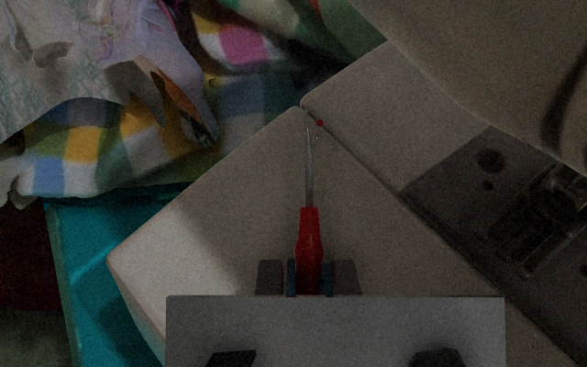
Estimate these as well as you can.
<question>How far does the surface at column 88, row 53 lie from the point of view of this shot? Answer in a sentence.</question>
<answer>The surface at column 88, row 53 has a depth from the camera of 0.30 m.</answer>
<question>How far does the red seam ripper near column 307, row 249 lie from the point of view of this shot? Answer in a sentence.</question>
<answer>The red seam ripper near column 307, row 249 has a depth from the camera of 0.17 m.</answer>
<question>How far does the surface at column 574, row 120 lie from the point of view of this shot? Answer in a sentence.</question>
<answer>The surface at column 574, row 120 has a depth from the camera of 0.09 m.</answer>
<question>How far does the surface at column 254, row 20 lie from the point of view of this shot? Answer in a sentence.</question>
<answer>The surface at column 254, row 20 has a depth from the camera of 0.33 m.</answer>
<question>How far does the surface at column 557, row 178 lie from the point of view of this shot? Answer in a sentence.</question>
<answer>The surface at column 557, row 178 has a depth from the camera of 0.19 m.</answer>
